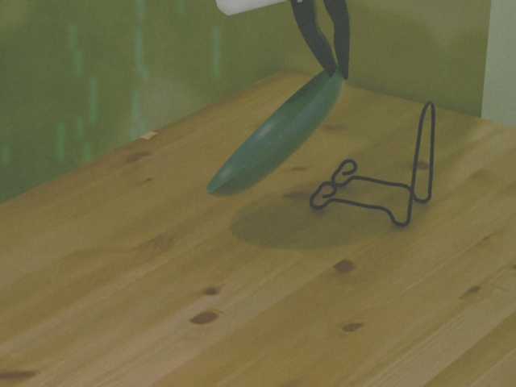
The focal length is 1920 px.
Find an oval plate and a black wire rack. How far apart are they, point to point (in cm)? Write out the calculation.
Oval plate: at (238, 175), depth ≈ 192.5 cm
Black wire rack: at (311, 199), depth ≈ 211.5 cm
Offset in the image plane ≈ 8.3 cm
Depth offset = 211.5 - 192.5 = 19.0 cm
Total distance = √(offset in the image plane² + depth offset²) = √(8.3² + 19.0²) = 20.7 cm
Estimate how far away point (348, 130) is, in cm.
235.3
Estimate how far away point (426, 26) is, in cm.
245.0
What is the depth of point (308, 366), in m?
1.78
